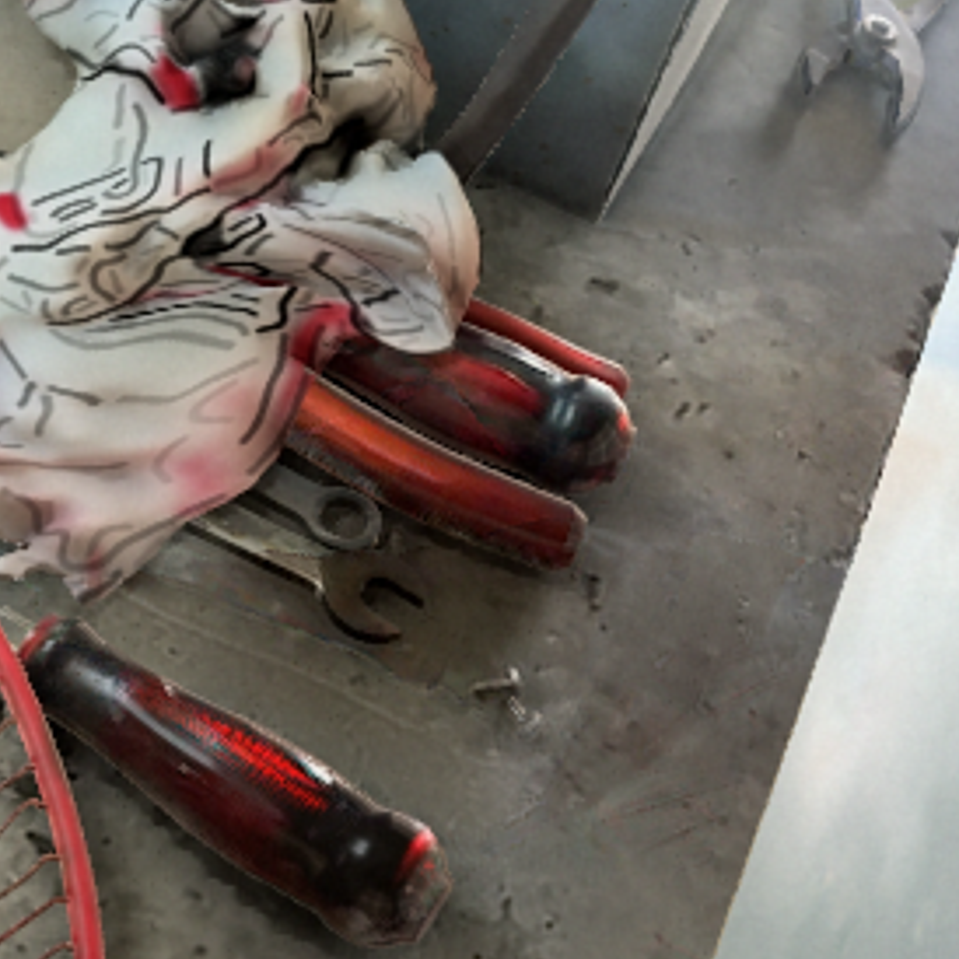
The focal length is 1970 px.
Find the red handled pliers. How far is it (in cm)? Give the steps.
Location: (334, 425)
Edge pixels: (298, 413), (576, 552)
Size in pixels = sqrt((576 - 298)^2 + (552 - 413)^2) = 311 px
Physical size ≈ 7.9 cm
Depth = focal length * physical size / size in pixels = 1970 * 7.9 / 311 = 50.0 cm
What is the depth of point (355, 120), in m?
0.529
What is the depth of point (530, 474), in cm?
51.5
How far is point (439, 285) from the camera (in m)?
0.494
